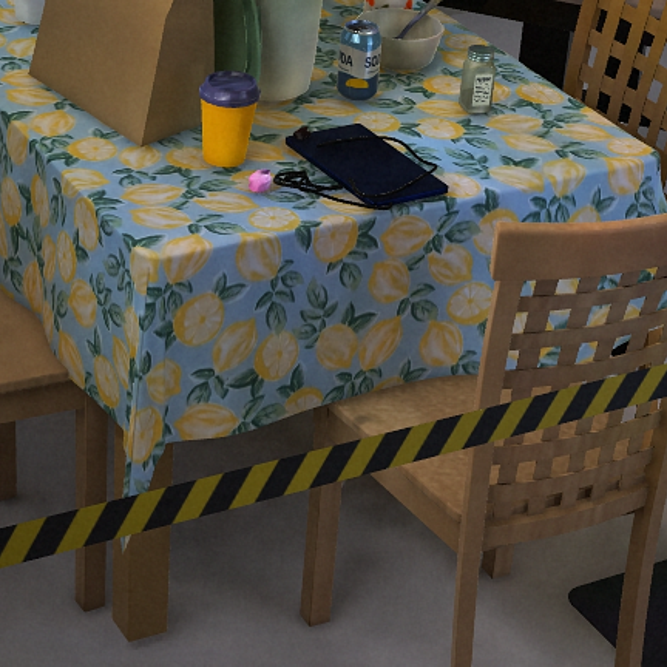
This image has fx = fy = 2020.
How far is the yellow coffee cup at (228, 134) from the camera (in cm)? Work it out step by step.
Actual span ≈ 6.9 cm
Opposite edges: (202, 132), (249, 136)
Span in pixels = √((249 - 202)² + (136 - 132)²) = 47 px
Depth = focal length · actual span / span in pixels = 2020 · 6.9 / 47 = 296.6 cm
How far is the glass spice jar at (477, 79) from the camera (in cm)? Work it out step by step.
Actual span ≈ 8.3 cm
Opposite edges: (474, 112), (479, 61)
Span in pixels = √((479 - 474)² + (112 - 61)²) = 51 px
Depth = focal length · actual span / span in pixels = 2020 · 8.3 / 51 = 328.7 cm
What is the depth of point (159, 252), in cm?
270.6
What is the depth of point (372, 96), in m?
3.21
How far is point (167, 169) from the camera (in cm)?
293.4
